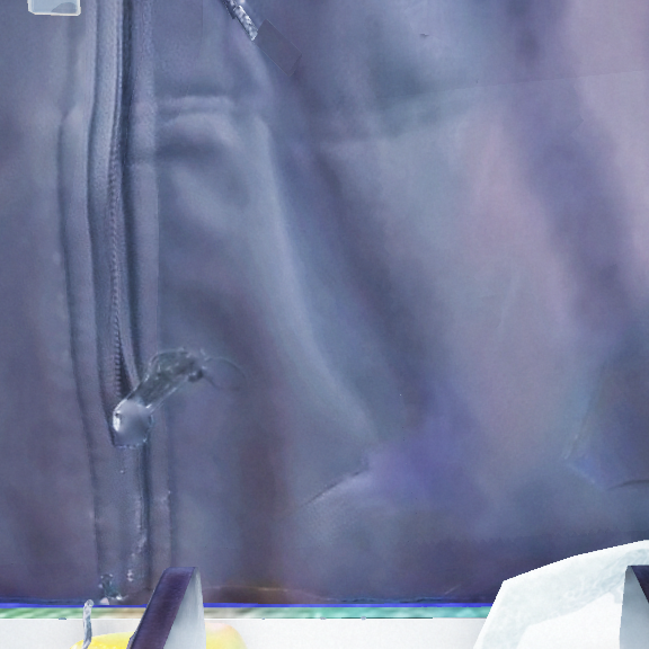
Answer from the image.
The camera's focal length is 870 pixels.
left-right and up-down from the tool axis to pixel (7,11) (mm) = 99 left, then 118 up
claw tip to pixel (204,252) distance (mm) = 102
